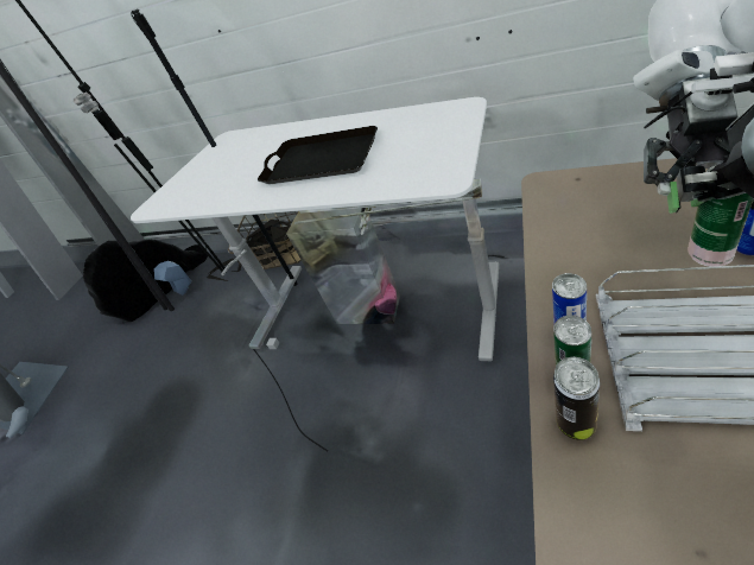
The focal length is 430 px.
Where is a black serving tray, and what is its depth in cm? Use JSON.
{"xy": [348, 153], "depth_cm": 149.9}
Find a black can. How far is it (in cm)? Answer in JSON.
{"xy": [572, 379], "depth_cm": 56.1}
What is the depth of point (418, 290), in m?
2.157
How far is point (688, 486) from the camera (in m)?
0.555
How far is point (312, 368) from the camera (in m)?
1.953
